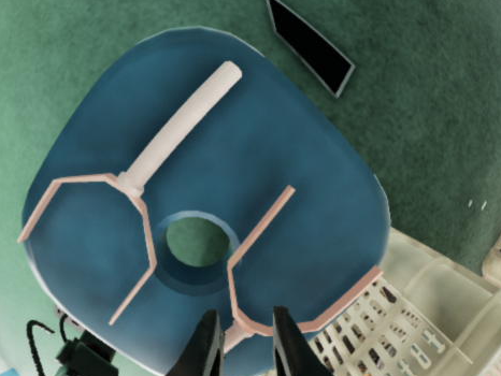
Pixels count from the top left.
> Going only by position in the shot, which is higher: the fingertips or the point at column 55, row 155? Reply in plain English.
The point at column 55, row 155 is higher in the shot.
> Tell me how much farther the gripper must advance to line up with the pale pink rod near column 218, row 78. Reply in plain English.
36 millimeters more.
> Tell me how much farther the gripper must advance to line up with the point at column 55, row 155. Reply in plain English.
36 millimeters more.
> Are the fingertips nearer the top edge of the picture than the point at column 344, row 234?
No.
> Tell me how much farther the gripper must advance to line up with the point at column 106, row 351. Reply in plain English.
108 millimeters more.
